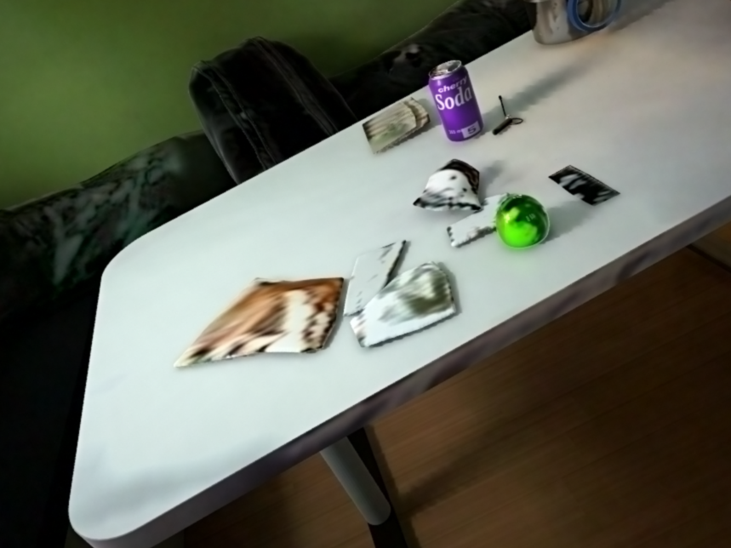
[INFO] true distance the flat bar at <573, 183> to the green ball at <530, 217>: 129 millimetres
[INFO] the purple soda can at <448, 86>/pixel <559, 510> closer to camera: The purple soda can at <448, 86>
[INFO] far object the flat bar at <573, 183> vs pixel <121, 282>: Pixel <121, 282>
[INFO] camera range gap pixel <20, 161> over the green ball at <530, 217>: 975 millimetres
